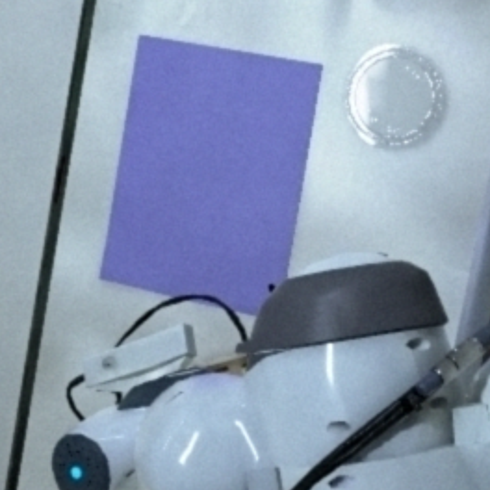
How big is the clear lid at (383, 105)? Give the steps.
True size ≈ 12.3 cm
Endpoints: (356, 133), (430, 59)
Size in the image = √((430 - 356)² + (133 - 59)²) = 105 px
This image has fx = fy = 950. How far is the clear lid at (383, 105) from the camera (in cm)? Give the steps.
Depth = focal length · true size / size in the image = 950 · 12.3 / 105 = 111.3 cm
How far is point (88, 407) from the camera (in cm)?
130.3
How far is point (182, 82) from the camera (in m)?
1.241
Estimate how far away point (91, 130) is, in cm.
128.7
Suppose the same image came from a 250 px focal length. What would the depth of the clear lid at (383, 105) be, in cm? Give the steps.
Depth = focal length · true size / size in the image = 250 · 12.3 / 105 = 29.3 cm
